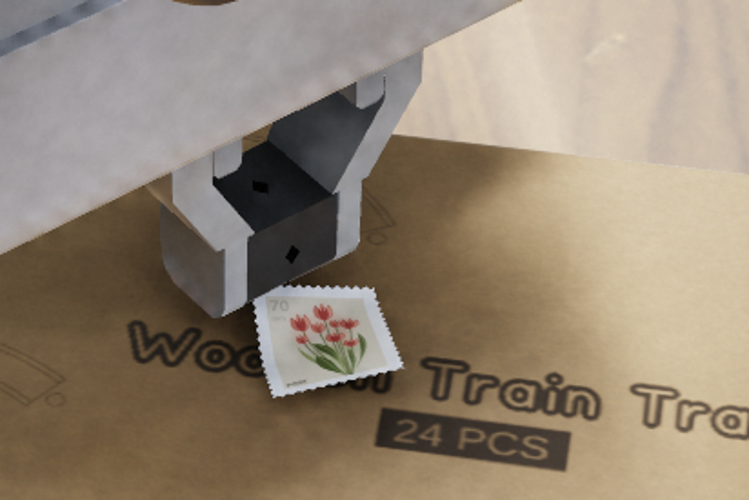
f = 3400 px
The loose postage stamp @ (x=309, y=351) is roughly 22 mm across.
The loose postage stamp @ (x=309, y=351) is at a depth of 571 mm.
